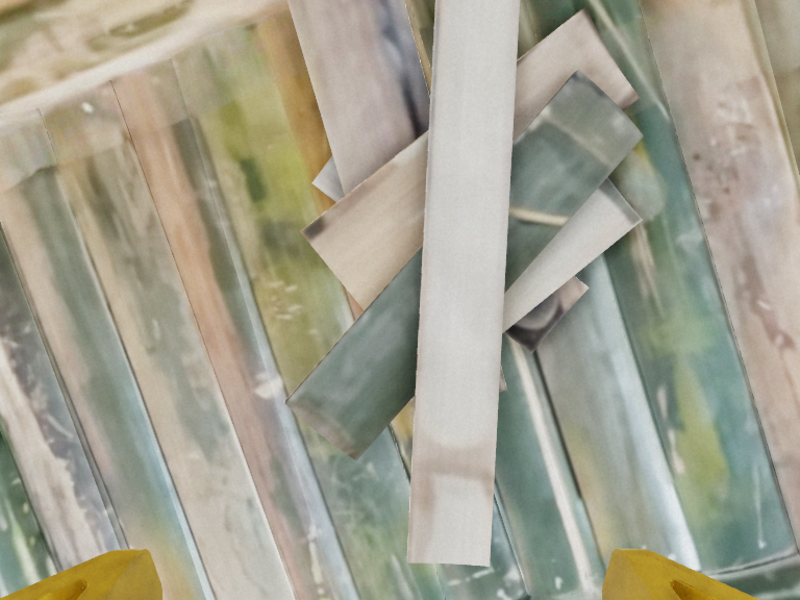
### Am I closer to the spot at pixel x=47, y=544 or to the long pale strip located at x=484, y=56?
the long pale strip located at x=484, y=56

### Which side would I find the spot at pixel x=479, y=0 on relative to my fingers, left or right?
right

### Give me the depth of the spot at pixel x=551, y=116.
30.8 centimetres

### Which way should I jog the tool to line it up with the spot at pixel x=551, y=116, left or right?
right

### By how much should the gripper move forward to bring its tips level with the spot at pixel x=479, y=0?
26.8 centimetres

